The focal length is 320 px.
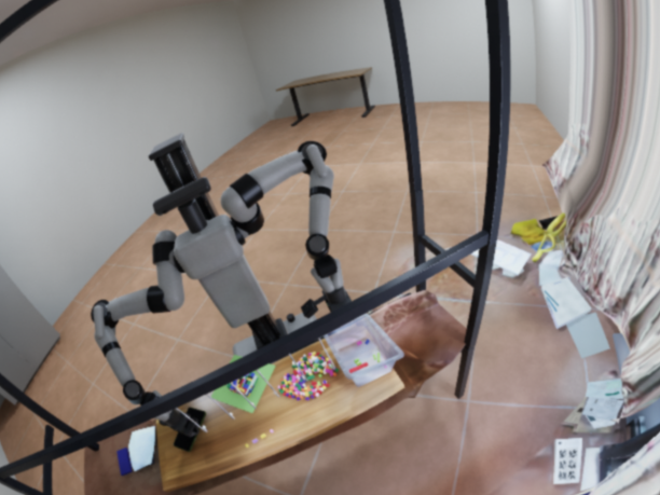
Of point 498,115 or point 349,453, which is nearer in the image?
point 498,115

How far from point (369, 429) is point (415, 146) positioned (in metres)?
1.141

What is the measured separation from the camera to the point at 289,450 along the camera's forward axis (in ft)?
2.700

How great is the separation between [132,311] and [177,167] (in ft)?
1.531

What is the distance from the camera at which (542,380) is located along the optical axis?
3.734 ft

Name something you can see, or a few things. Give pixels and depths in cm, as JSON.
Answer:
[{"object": "white paper", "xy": [143, 456], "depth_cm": 85.1}, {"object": "clear plastic tub", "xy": [377, 338], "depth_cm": 97.3}]

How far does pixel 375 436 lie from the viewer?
118.0 centimetres

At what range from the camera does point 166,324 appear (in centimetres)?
207.2

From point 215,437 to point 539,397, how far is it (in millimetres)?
1341

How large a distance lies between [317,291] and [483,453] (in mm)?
1326

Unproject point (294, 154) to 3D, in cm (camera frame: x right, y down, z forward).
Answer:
(-10.4, -27.2, 90.4)

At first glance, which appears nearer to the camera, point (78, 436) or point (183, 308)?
point (78, 436)

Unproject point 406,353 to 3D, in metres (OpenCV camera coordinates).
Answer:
(0.255, 0.354, 1.005)

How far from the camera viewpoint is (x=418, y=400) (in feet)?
4.138

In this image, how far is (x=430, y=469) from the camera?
100.1 cm

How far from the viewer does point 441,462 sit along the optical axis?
3.323 feet

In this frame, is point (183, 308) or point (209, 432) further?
point (183, 308)

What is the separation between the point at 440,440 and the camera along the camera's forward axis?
3.569 feet
